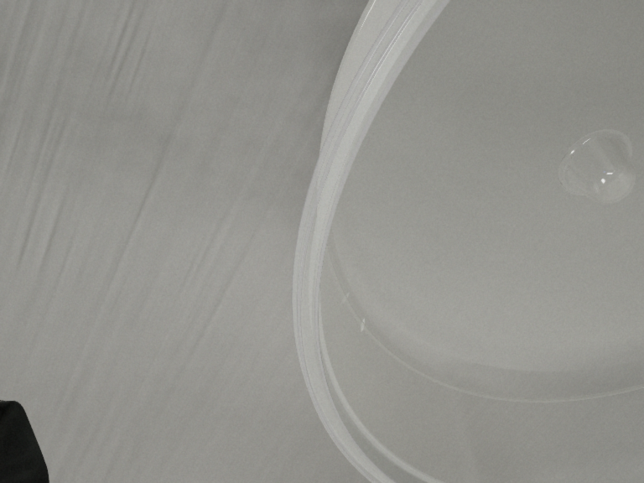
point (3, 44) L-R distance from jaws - Left by 0.082 m
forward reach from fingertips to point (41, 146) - 0.103 m
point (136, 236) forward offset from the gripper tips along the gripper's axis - 0.106 m
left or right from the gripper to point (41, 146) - Left
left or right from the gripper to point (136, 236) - Left
